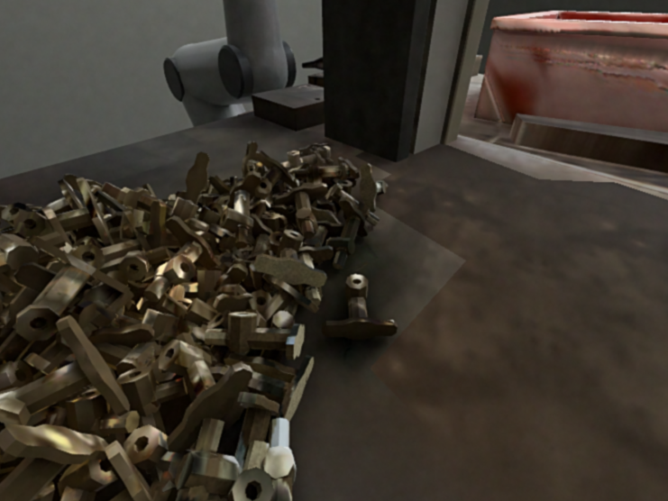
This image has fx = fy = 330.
depth of the point at (611, 44):
16.7 inches
the point at (17, 223) range from camera:
7.0 inches
farther one between the point at (215, 403) and the point at (377, 115):
the point at (377, 115)
the point at (188, 301) observed depth:
7.6 inches
d(the point at (188, 301), the point at (377, 115)):
12.4 inches
camera-to-point at (127, 494) distance:
4.4 inches
